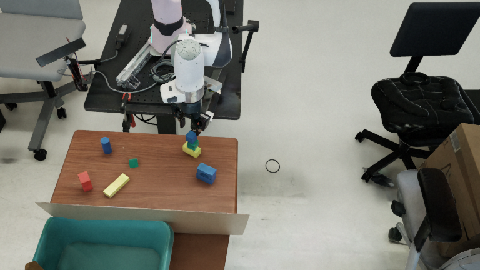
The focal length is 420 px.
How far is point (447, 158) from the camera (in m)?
1.488
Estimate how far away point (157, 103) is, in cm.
161.5
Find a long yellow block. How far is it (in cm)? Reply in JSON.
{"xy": [116, 184], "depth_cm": 138.6}
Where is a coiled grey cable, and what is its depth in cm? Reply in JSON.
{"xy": [158, 79], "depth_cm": 167.0}
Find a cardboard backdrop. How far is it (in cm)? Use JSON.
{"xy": [220, 225], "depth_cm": 131.7}
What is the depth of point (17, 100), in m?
2.472
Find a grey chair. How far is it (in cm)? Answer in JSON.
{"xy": [423, 227], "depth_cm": 141.8}
